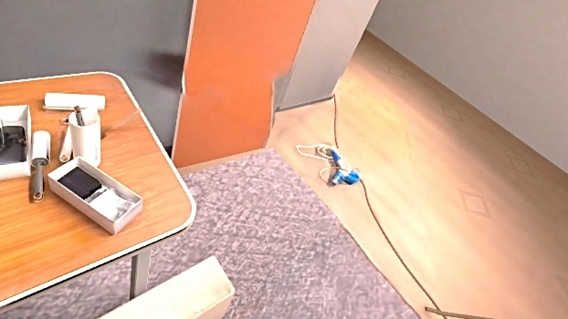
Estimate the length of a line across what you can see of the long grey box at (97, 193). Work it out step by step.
True span ≈ 23.4 cm
Edge pixels: (60, 167), (132, 219)
Span in pixels = √((132 - 60)² + (219 - 167)²) = 89 px
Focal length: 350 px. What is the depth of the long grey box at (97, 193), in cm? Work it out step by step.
Distance = focal length × true span / span in pixels = 350 × 23.4 / 89 = 92.0 cm
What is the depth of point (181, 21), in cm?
149.8
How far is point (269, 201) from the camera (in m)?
1.965
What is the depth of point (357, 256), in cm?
185.8
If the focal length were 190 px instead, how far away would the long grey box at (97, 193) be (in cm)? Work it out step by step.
Distance = focal length × true span / span in pixels = 190 × 23.4 / 89 = 50.0 cm
